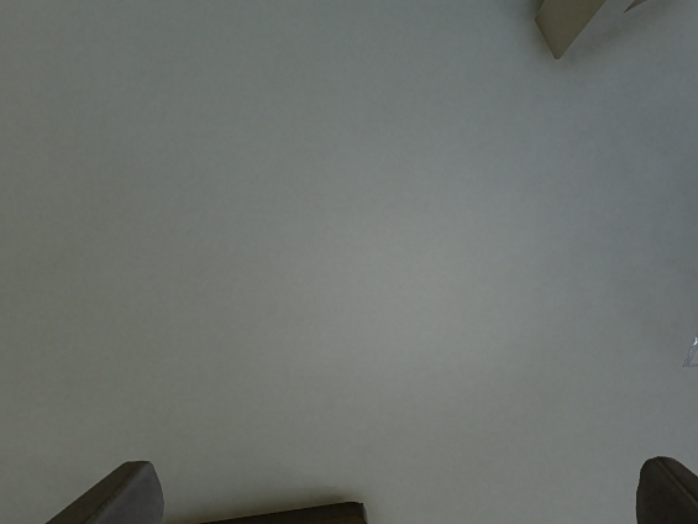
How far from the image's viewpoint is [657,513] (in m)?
0.09

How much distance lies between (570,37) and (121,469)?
19.1 cm

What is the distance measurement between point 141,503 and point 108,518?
11 millimetres

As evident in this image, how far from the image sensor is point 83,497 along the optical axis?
0.09 metres

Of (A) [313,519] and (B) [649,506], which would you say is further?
(A) [313,519]

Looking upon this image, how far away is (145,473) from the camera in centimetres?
9.5

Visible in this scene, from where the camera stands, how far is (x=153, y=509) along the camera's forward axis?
3.88 inches

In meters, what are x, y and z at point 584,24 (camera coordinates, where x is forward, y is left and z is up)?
(0.165, -0.081, 0.082)

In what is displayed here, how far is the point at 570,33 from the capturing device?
177mm

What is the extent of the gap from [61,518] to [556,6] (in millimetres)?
202

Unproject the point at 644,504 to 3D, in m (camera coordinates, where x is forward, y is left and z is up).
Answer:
(0.091, -0.056, -0.046)

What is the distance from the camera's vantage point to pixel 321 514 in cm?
26.7

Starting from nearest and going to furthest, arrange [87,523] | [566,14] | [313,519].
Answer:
[87,523], [566,14], [313,519]

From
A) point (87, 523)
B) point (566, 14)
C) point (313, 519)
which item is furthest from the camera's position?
point (313, 519)

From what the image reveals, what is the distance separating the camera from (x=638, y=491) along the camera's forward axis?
9.4 centimetres

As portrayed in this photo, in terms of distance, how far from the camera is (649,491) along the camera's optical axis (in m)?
0.09

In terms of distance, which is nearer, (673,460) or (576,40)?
(673,460)

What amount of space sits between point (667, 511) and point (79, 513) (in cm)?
9.7

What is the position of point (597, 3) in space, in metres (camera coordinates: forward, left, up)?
(0.152, -0.079, 0.082)

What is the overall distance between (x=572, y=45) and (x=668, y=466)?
0.16m

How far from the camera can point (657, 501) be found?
8.5 centimetres

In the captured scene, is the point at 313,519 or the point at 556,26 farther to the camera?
the point at 313,519
